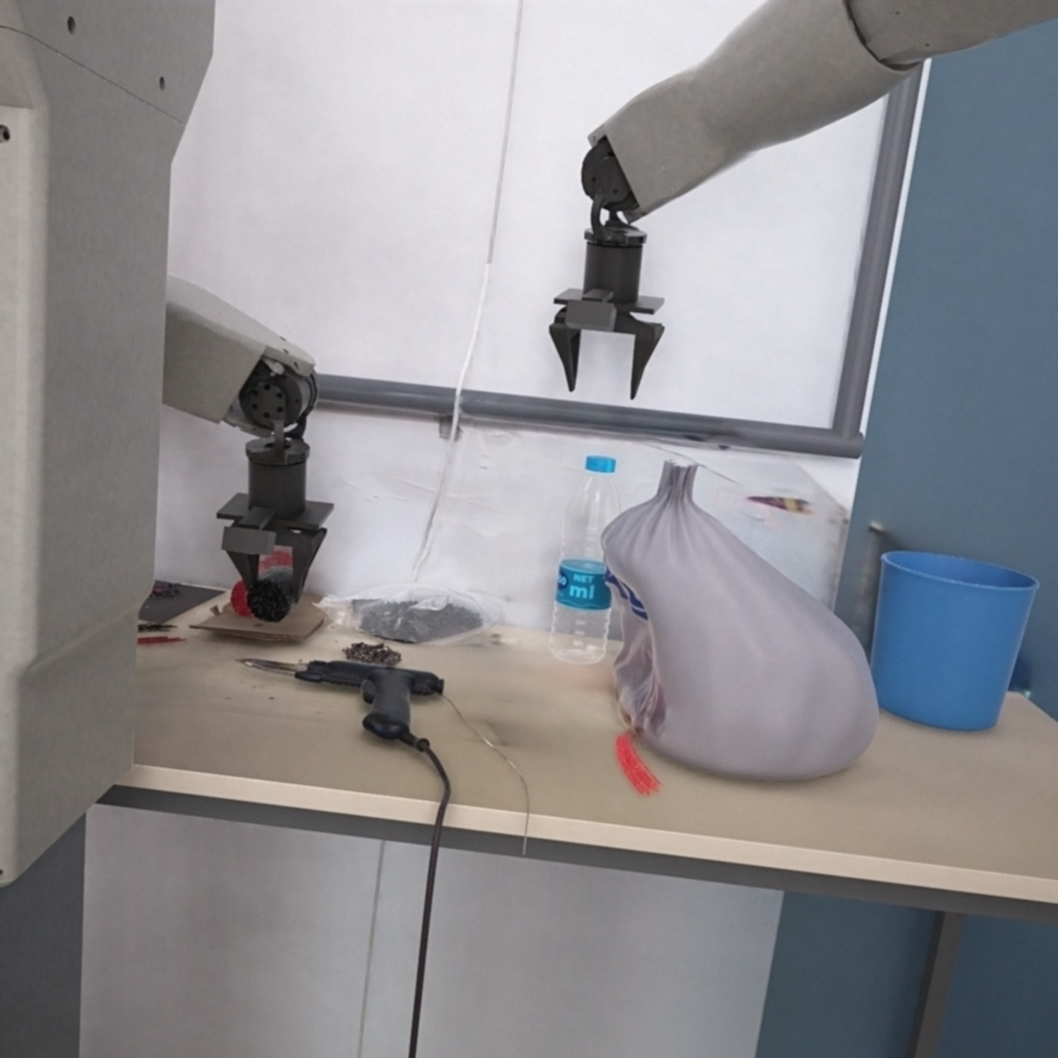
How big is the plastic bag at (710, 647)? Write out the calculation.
Actual span: about 28.7 cm
Opposite edges: (602, 530), (827, 773)
Apparent span = sqrt((827 - 602)^2 + (773 - 530)^2) = 331 px
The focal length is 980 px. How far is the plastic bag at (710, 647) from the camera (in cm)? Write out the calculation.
Depth = focal length * actual span / apparent span = 980 * 28.7 / 331 = 85.0 cm
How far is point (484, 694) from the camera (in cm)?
95.3
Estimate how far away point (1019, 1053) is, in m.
1.298
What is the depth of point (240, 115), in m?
1.115
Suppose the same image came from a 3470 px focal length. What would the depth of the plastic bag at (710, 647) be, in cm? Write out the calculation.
Depth = focal length * actual span / apparent span = 3470 * 28.7 / 331 = 300.9 cm
